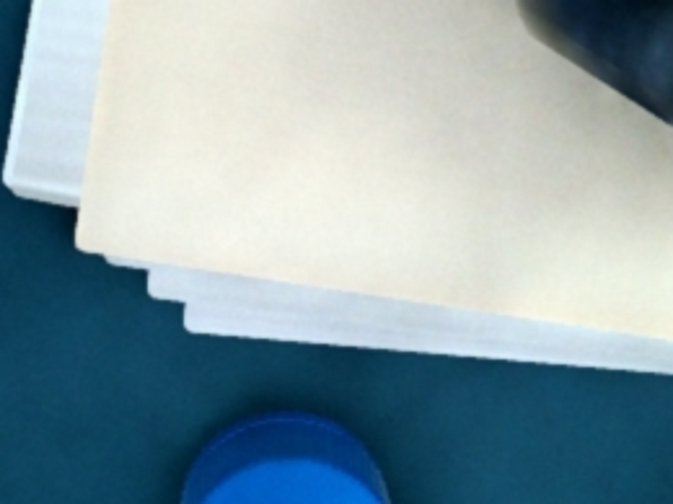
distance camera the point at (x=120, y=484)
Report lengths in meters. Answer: approximately 0.224 meters
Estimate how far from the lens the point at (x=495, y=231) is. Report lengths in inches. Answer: approximately 8.3 inches
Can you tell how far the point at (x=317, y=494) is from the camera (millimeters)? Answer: approximately 209 millimeters
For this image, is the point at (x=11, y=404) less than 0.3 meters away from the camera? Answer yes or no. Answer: yes
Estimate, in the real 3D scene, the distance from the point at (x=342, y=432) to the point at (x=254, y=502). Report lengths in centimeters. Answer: approximately 2.0 centimeters
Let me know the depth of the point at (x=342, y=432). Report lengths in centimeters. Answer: approximately 22.2 centimeters
